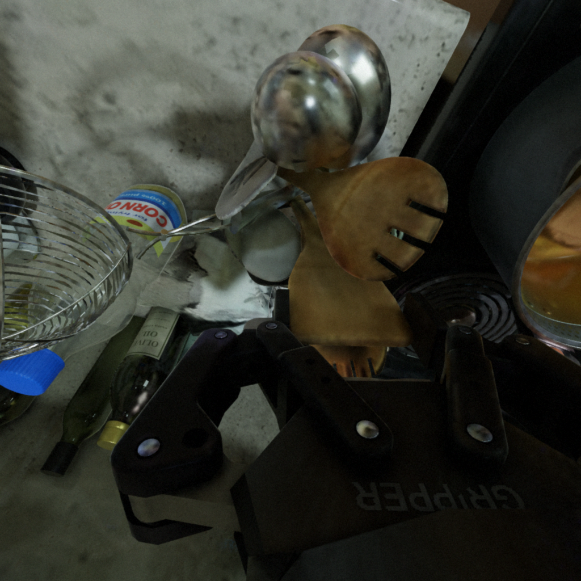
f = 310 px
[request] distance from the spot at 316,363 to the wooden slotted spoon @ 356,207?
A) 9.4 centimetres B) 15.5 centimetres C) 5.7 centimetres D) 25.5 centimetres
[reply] A
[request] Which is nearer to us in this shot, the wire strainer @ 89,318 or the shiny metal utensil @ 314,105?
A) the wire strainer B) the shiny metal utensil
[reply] B
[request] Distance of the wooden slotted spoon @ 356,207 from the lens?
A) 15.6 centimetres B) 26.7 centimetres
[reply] A
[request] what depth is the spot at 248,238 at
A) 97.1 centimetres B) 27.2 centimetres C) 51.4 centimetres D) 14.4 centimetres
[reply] B
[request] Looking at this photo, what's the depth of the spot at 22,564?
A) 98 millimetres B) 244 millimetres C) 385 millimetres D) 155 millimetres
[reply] C
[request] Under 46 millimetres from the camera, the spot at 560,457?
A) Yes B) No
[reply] B
